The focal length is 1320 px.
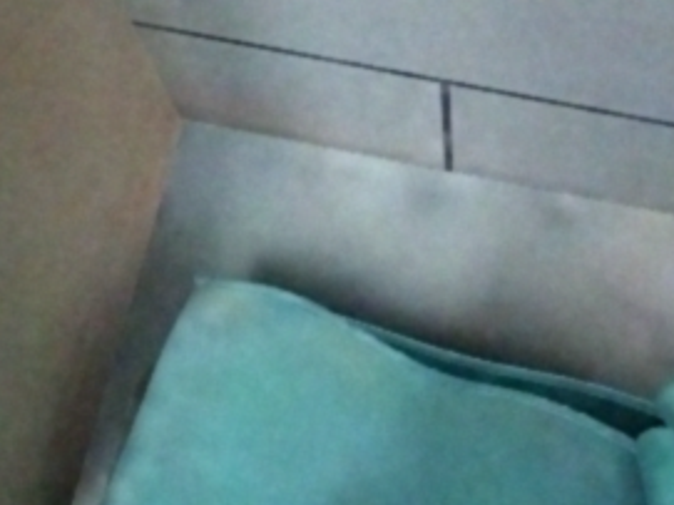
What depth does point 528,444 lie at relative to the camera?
0.613 ft

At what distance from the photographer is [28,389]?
0.188 m

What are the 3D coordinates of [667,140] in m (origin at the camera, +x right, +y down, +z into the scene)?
(0.049, -0.017, 0.192)

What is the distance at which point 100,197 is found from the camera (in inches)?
7.88

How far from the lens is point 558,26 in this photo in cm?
16.7

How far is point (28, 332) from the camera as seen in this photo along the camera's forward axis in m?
0.184

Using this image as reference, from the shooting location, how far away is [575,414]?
18.4cm

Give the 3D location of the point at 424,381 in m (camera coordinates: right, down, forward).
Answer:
(0.013, 0.019, 0.193)

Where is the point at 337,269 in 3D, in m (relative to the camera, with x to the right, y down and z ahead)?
(0.000, 0.003, 0.223)

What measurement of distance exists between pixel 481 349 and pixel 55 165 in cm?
7.6

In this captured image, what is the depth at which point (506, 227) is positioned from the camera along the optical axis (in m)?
0.222

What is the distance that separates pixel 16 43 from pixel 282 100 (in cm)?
6.0

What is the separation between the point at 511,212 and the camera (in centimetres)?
22.3

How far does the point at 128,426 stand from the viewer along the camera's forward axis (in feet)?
0.704
